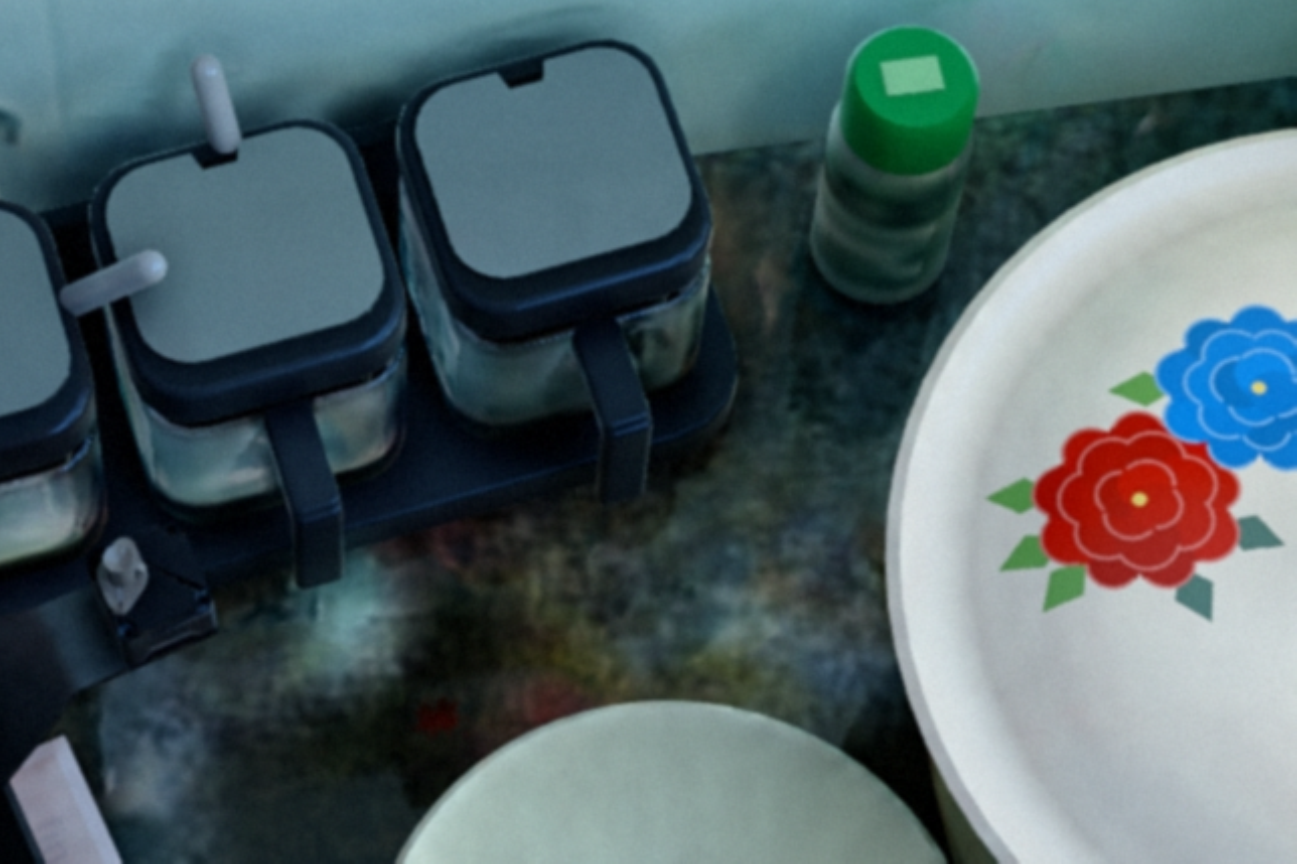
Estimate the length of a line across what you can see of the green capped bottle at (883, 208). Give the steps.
Real span: about 4.0 cm
Edges: (817, 196), (954, 221)
Apparent span = sqrt((954 - 817)^2 + (221 - 196)^2) = 139 px
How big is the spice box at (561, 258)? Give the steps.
Real span: about 12.8 cm
Edges: (509, 60), (625, 501)
Apparent span = sqrt((625 - 509)^2 + (501 - 60)^2) = 456 px
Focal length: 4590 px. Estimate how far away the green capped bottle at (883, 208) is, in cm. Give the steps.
Distance = focal length * real span / apparent span = 4590 * 4.0 / 139 = 132.1 cm
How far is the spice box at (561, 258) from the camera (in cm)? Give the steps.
Distance = focal length * real span / apparent span = 4590 * 12.8 / 456 = 128.8 cm
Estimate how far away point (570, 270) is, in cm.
125.8
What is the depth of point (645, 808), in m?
1.250
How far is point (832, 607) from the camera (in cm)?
132.0
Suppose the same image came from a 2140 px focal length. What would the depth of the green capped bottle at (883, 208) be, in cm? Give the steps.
Distance = focal length * real span / apparent span = 2140 * 4.0 / 139 = 61.6 cm
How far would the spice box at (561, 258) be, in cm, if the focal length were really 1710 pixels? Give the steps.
Distance = focal length * real span / apparent span = 1710 * 12.8 / 456 = 48.0 cm
